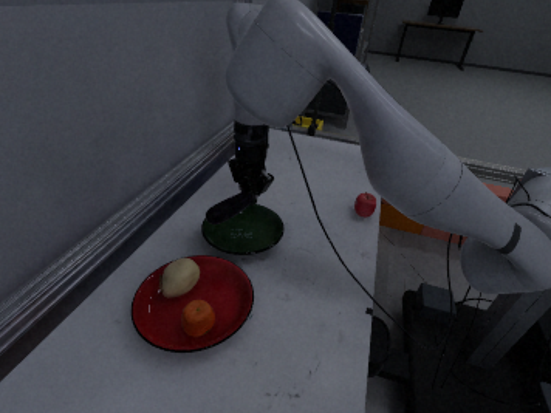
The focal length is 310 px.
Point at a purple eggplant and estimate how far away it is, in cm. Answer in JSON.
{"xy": [237, 200], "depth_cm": 74.6}
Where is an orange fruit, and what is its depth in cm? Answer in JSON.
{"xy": [201, 311], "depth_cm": 59.3}
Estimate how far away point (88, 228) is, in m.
0.874
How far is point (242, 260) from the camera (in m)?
0.788
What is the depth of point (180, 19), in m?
1.044
